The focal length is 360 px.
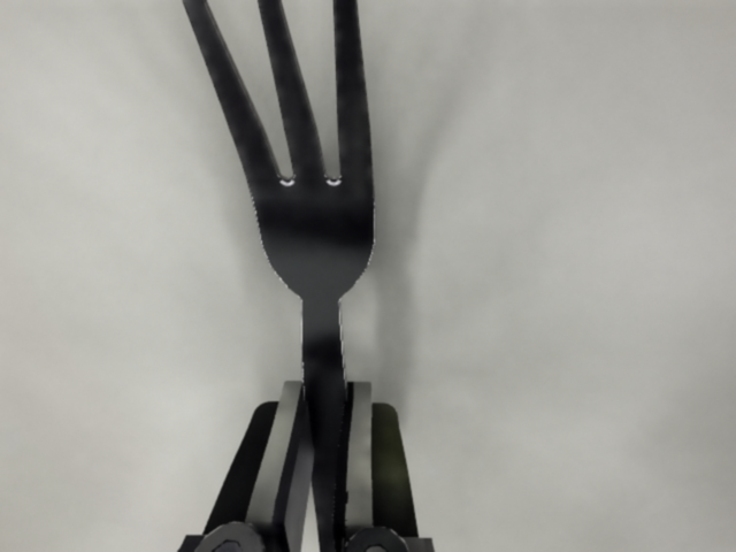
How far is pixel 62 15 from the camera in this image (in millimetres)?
72

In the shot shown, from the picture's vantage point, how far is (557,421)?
12.5 cm

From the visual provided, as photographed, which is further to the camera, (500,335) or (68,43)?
(500,335)

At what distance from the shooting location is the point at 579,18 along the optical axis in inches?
2.76

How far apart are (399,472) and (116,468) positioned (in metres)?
0.130

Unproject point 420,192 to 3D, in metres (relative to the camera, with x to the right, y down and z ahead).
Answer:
(0.013, -0.020, 0.087)

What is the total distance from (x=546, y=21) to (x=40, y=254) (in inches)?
5.30

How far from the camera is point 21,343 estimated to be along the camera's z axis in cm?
11.3

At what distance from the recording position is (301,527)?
0.269 feet

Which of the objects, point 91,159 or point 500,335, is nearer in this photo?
point 91,159

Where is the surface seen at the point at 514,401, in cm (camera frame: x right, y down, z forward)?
(4.9, 4.2, 12.1)

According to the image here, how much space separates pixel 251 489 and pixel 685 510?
0.594 feet

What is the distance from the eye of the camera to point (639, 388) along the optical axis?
0.382 ft

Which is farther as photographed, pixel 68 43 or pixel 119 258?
pixel 119 258

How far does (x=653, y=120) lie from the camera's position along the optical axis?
78 millimetres

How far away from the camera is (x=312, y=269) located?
0.265ft

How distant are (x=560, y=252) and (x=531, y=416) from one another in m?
0.063

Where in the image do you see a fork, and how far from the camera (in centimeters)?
(304, 243), 7.9 centimeters
